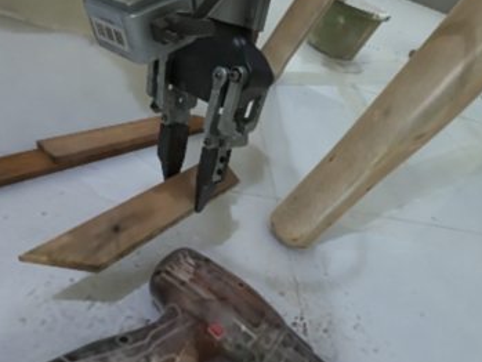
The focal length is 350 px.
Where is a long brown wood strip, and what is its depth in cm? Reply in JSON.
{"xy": [37, 163], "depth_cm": 35.6}
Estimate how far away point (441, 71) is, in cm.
27.3
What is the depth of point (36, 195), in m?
0.34
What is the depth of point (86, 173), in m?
0.38
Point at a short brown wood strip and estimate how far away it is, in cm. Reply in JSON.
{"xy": [68, 143], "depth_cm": 37.9}
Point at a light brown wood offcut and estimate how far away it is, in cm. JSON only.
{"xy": [100, 242], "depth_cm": 23.8}
